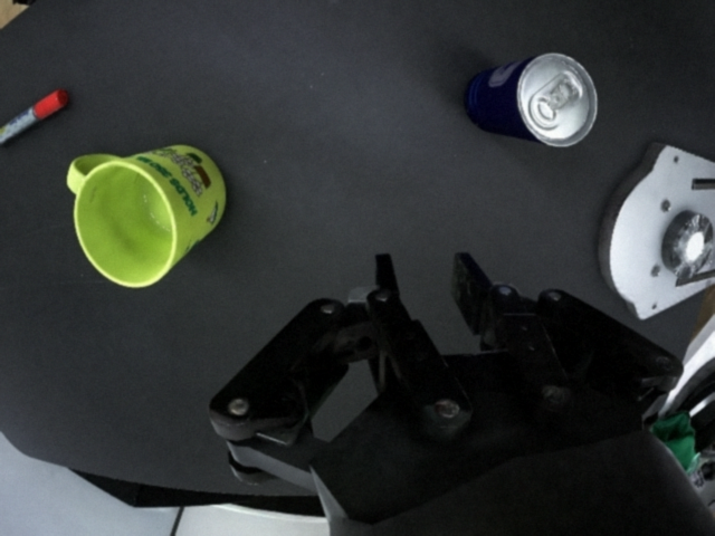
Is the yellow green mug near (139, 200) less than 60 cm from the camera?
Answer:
yes
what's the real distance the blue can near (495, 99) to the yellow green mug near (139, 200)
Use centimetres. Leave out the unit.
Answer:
28.6
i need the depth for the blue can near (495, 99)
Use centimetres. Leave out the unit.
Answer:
19.1
